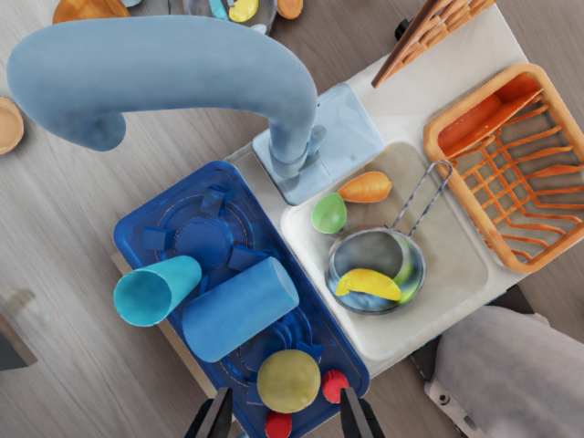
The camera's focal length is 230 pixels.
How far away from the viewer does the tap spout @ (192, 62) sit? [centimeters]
about 5.0 cm
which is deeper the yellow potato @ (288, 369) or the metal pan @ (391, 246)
the metal pan
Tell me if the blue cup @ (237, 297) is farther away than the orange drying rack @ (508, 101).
no
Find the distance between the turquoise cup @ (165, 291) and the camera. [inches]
about 6.4 in
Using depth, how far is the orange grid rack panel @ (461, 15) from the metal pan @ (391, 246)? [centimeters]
about 19.8 cm
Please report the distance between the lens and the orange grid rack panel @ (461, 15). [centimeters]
about 17.0 cm
